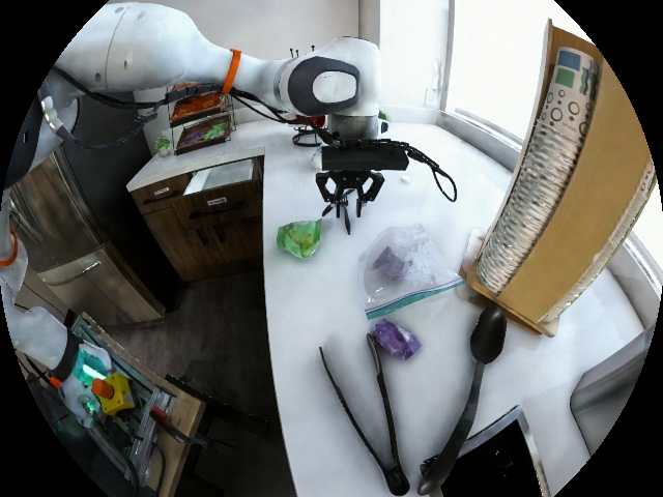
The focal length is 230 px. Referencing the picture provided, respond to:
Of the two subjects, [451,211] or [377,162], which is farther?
[451,211]

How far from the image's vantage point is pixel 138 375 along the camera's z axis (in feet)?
1.056

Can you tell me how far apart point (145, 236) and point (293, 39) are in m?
1.503

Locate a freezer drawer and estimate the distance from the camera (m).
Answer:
(105, 282), 0.800 m

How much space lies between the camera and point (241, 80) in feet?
0.891

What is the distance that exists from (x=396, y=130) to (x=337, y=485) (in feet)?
4.217

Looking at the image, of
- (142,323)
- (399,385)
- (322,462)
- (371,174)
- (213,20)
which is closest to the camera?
(322,462)

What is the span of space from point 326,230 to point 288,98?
0.288 meters

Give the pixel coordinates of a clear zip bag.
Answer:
[393,263]

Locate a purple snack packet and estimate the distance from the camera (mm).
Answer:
(403, 340), 290 mm

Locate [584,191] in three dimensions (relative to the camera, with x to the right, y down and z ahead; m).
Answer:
(0.289, -0.066, 0.140)

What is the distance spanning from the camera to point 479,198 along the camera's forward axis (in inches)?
23.34

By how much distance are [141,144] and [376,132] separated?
1.560 meters

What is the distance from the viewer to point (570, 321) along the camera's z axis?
282 mm

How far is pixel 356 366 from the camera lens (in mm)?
288

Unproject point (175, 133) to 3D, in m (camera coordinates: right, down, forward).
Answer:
(-1.046, -0.775, 1.157)

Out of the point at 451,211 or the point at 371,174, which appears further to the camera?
the point at 451,211

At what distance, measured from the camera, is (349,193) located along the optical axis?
0.588 meters

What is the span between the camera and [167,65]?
0.448 feet

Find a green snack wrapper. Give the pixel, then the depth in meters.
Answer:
(308,239), 0.428 meters

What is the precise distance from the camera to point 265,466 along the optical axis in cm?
68.2
